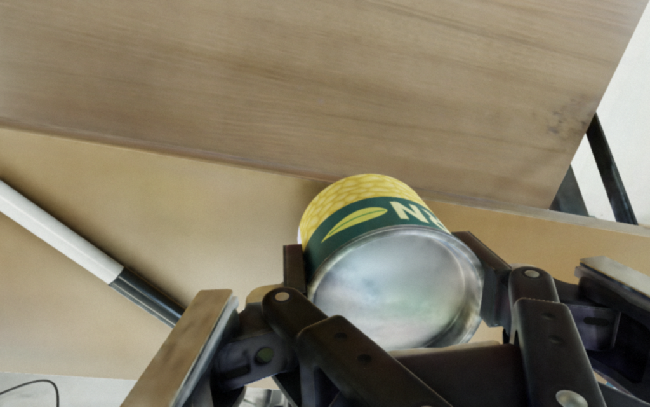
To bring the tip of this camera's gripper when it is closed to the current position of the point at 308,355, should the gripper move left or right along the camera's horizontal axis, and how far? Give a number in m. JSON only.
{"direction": "left", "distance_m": 0.025}

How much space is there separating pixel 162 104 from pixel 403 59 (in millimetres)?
184

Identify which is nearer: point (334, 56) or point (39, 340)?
point (39, 340)

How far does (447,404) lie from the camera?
7.1 cm

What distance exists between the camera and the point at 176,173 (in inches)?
7.52

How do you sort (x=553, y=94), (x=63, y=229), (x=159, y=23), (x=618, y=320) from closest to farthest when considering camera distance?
(x=618, y=320) → (x=63, y=229) → (x=159, y=23) → (x=553, y=94)

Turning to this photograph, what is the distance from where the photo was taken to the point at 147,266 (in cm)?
21.1

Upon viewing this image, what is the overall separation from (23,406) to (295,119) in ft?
5.232

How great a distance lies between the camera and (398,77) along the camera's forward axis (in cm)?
31.1

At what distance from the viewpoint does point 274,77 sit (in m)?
0.301

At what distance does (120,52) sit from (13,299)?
0.173 meters

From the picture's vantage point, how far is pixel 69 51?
27.9 cm

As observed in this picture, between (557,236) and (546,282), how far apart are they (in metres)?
0.133

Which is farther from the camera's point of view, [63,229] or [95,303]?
[95,303]

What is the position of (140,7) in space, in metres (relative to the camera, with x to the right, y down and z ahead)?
(-0.125, -0.132, 0.272)

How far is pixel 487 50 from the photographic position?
1.015 feet

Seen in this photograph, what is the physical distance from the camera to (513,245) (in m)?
0.231

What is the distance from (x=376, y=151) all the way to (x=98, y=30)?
0.219 meters

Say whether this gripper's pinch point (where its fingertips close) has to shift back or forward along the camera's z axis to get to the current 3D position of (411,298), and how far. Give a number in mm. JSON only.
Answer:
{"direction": "back", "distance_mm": 23}

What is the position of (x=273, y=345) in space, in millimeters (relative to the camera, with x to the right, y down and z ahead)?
(-14, 40, 113)

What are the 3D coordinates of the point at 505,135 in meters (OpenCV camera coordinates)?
(0.153, -0.057, 0.341)

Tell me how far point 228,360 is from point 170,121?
0.795 ft

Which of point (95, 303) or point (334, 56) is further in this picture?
point (334, 56)

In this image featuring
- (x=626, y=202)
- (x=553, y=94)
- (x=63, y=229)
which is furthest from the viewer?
(x=553, y=94)

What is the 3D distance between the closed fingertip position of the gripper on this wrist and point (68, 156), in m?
0.144

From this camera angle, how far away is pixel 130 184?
0.627 ft

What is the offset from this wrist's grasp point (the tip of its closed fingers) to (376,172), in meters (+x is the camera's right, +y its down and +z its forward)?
(0.022, -0.048, 0.171)
